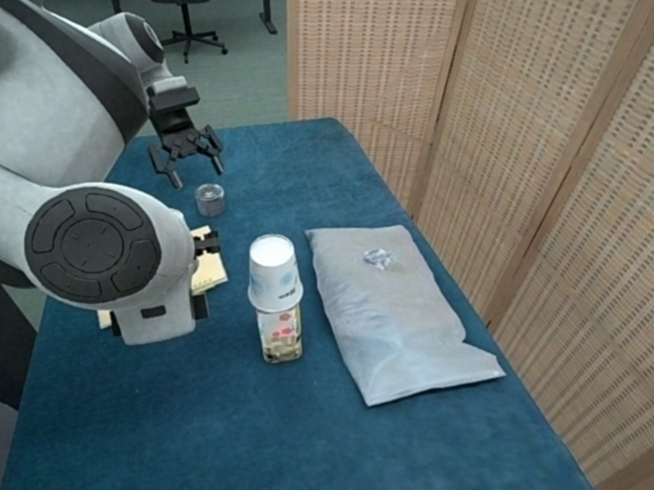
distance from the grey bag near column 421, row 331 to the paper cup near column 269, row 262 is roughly 28 centimetres
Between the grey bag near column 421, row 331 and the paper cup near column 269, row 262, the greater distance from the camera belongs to the grey bag.
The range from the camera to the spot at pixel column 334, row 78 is 127 centimetres.
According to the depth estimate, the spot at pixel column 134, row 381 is 59 centimetres from the camera.
